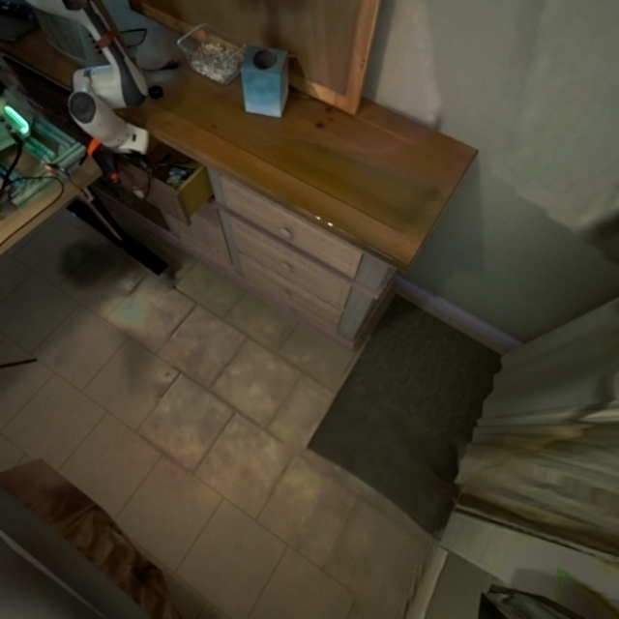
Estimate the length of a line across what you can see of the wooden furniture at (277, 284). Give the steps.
Real size: about 51.2 cm
Endpoints: (240, 263), (340, 321)
Apparent size = sqrt((340 - 240)^2 + (321 - 263)^2) = 116 px
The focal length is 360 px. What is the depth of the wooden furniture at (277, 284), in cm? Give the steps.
Depth = focal length * real size / apparent size = 360 * 51.2 / 116 = 158.9 cm
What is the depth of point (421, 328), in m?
1.817
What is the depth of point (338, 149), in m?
1.065
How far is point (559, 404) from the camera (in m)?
1.157
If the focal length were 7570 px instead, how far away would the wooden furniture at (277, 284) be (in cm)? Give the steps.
Depth = focal length * real size / apparent size = 7570 * 51.2 / 116 = 3341.2 cm
